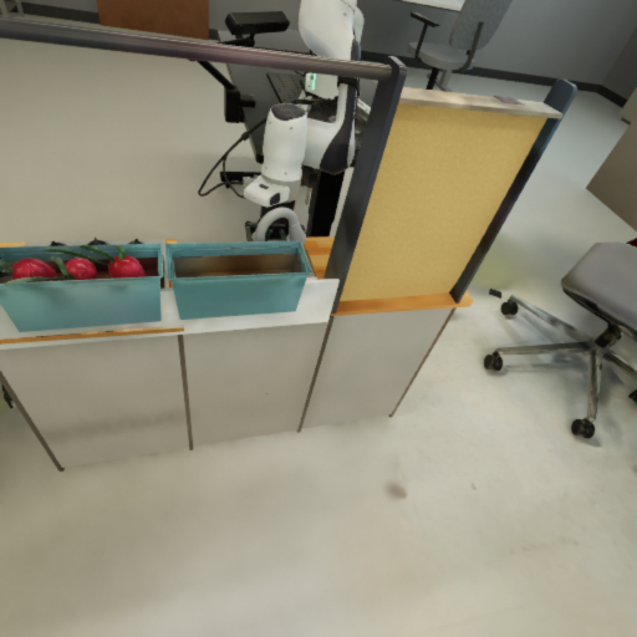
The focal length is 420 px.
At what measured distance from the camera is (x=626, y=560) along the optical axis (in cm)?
127.1

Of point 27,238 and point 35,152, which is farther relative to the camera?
point 35,152

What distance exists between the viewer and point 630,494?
1.430 meters

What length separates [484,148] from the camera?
2.532ft

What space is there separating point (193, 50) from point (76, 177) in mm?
1946

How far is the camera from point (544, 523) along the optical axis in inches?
51.40

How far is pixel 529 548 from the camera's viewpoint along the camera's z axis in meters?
1.245

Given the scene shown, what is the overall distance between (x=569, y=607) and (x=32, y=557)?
1.413 metres

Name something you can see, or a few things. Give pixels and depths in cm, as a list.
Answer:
- planter box (268, 279): 77.4 cm
- office chair (597, 285): 155.3 cm
- red radish (128, 266): 71.7 cm
- grey tap (300, 237): 89.0 cm

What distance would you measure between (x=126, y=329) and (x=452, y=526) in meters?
1.073

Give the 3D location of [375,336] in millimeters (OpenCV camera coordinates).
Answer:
(146, 47, 1076)

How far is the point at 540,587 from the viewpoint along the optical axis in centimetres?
117.4

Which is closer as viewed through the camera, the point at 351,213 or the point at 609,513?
the point at 351,213

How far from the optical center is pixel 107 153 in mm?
2318

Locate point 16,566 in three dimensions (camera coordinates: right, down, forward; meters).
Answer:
(-0.723, 0.595, 0.999)

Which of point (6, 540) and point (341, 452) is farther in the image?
point (341, 452)

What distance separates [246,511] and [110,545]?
0.350m

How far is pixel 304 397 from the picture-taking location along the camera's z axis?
1.211 meters
